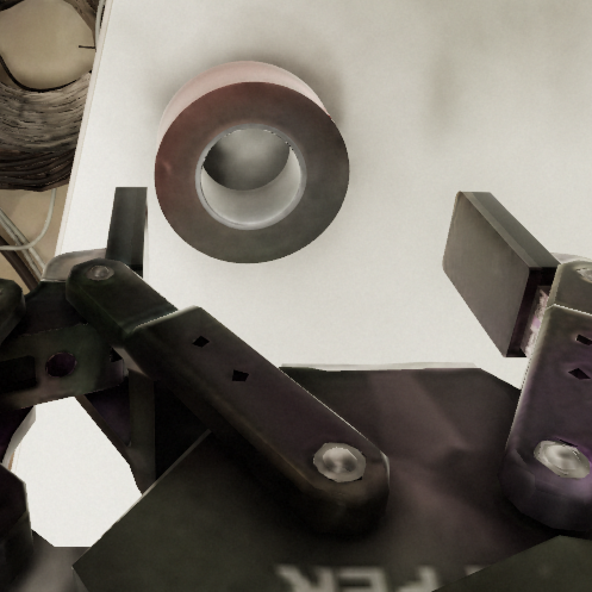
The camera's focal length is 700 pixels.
Operator: Want to know: point (411, 114) or point (527, 17), nearer the gripper tips?
Robot: point (411, 114)
Operator: up or down in the picture so the gripper points at point (457, 37)
Robot: up
Operator: Relative to the gripper, how far over to the left or right is point (457, 37)? Measure in inches.
Robot: 1.9 right
